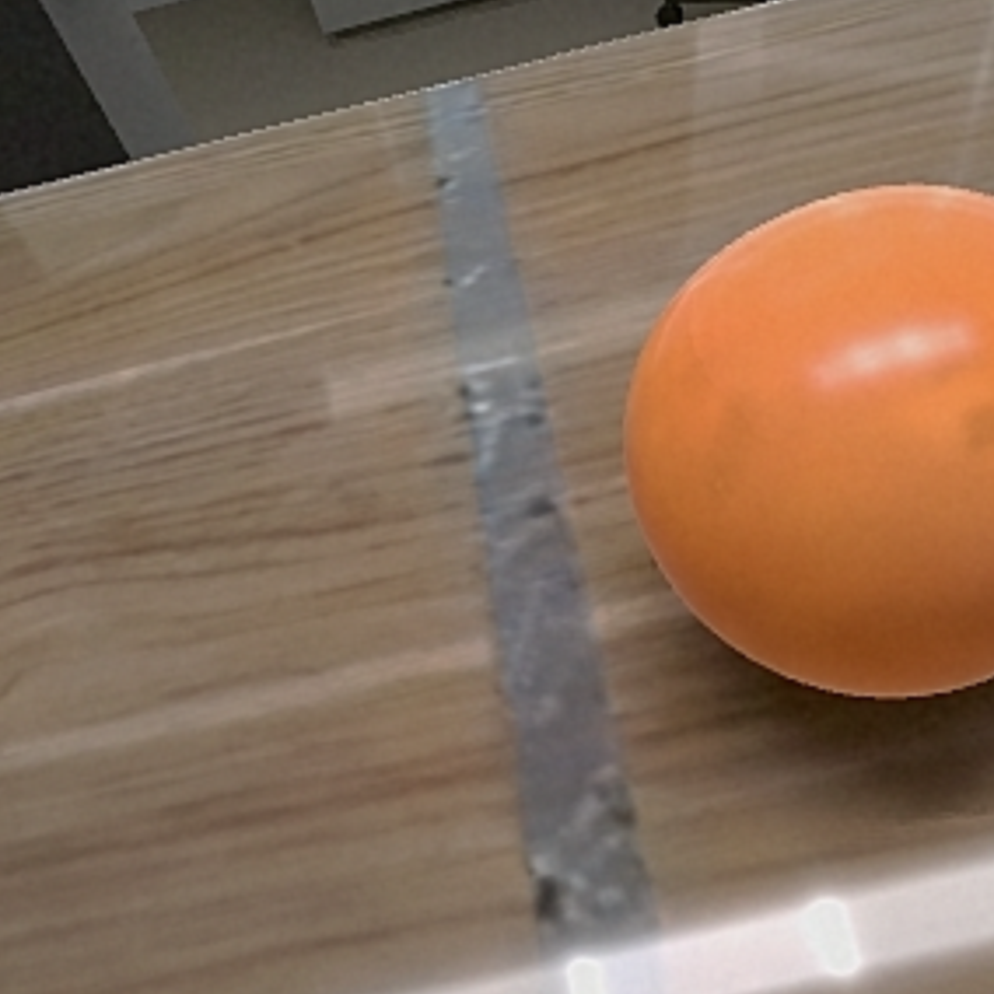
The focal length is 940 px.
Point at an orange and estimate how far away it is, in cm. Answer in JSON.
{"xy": [831, 442], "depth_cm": 11.2}
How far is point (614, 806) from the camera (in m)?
0.159
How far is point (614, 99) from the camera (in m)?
0.289
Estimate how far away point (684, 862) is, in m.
0.152
